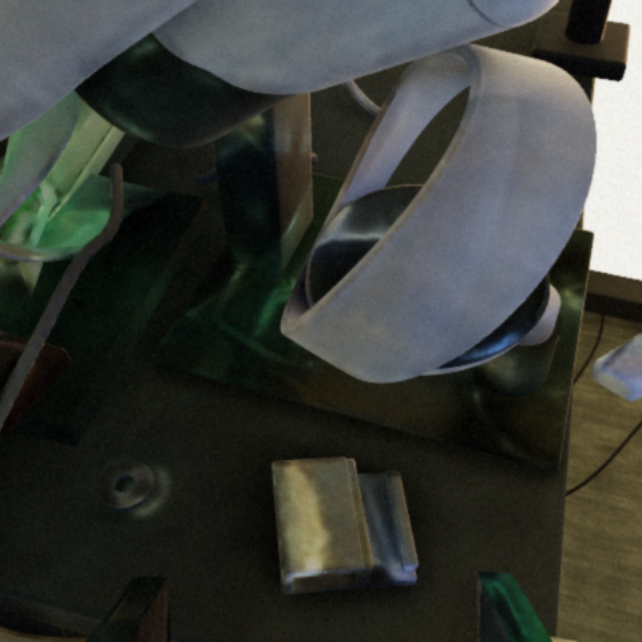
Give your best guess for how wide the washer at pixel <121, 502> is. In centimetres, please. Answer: 1.9 cm.
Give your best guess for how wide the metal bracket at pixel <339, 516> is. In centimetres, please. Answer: 4.2 cm.
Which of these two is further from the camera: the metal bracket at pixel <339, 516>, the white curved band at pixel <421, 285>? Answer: The metal bracket.
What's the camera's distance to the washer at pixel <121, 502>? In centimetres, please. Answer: 25.8 cm.
